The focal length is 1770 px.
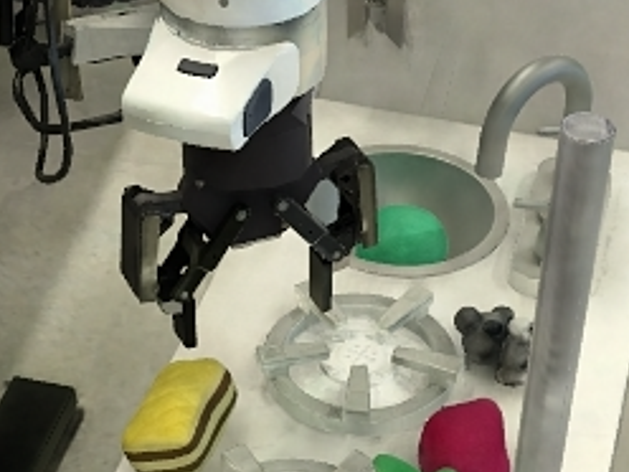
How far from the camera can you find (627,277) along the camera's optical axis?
4.188ft

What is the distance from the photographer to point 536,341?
86.3cm

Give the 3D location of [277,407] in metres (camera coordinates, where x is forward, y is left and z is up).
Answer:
(1.161, 0.024, -0.113)

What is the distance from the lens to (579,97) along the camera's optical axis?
1.231 m

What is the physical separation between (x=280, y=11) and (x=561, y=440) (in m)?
0.261

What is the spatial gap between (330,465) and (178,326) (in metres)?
0.144

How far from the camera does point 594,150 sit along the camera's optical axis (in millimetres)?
785

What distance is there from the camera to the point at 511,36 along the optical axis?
137.1cm

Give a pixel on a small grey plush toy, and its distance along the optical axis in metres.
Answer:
[490,341], 1.180 metres

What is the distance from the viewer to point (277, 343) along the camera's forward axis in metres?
1.192

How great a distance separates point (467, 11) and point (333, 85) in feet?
0.446

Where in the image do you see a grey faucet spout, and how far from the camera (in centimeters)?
[511,105], 118.6 centimeters

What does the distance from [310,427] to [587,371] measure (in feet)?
0.646

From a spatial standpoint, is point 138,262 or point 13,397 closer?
point 138,262

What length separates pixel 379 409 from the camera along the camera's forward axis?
3.751 feet

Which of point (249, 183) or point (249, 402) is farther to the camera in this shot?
point (249, 402)

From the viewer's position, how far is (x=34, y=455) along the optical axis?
1704mm

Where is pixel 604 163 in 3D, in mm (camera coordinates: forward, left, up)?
(792, -131, 33)
